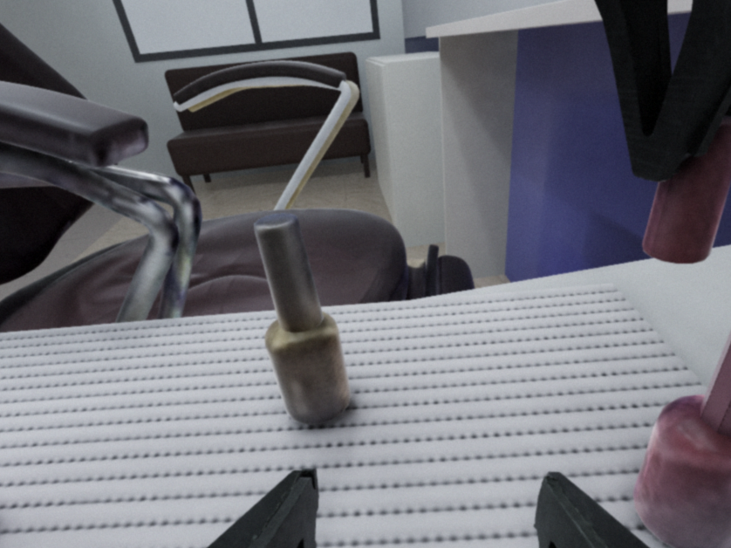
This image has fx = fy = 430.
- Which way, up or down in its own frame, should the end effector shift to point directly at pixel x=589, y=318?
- down
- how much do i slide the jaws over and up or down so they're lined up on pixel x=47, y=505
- left 0.127 m / down 0.043 m
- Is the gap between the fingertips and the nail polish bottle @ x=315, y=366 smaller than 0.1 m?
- yes
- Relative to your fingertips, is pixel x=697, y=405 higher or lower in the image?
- higher
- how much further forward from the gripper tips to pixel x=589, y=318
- 0.124 m
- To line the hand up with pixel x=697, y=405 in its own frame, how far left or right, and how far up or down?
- right 0.068 m / up 0.011 m
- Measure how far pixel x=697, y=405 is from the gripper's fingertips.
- 0.072 m
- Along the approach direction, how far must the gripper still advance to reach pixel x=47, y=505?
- 0.030 m
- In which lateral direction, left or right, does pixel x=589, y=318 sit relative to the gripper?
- right
